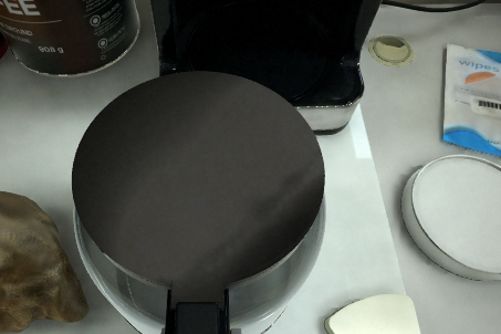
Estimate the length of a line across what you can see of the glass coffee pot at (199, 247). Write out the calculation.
Actual size ≈ 12.5 cm
Edge pixels: (74, 227), (325, 227)
Apparent size = 325 - 74 = 251 px
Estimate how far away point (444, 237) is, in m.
0.47
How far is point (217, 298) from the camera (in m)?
0.15
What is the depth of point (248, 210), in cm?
17.4
